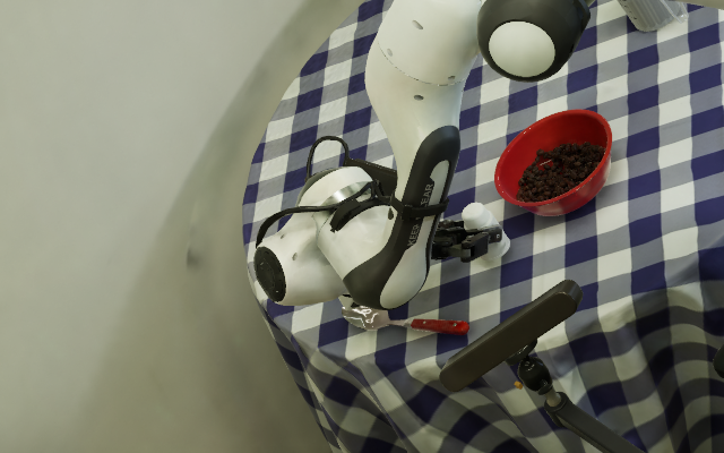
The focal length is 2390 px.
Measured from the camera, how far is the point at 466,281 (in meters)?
3.019

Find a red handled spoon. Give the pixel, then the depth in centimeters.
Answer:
[367, 318], 305.5 centimeters

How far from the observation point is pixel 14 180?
10.762 ft

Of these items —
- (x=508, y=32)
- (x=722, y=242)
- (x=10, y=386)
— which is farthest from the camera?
(x=10, y=386)

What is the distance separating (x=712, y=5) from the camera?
96.06 inches

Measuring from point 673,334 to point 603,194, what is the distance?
8.00 inches

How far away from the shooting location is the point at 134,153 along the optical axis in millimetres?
3459

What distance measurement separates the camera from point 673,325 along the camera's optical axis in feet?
9.563

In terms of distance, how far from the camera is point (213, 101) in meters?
3.587

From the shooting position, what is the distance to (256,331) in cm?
367.0

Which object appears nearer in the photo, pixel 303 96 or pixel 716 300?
pixel 716 300

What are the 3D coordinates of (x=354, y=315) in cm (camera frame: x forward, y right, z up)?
(305.8, -0.9, -11.3)

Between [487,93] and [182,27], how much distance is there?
1.718 ft

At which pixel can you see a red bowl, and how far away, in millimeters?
(562, 130), 3072 millimeters

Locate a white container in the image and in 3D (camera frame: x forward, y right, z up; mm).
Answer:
(474, 220), at (2969, 140, 8)

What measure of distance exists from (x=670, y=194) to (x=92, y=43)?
910mm

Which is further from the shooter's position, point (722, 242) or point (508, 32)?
point (722, 242)

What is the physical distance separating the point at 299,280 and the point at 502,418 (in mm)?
417

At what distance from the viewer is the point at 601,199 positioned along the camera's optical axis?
2998mm

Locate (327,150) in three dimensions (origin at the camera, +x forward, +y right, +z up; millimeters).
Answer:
(3356, -48, 107)
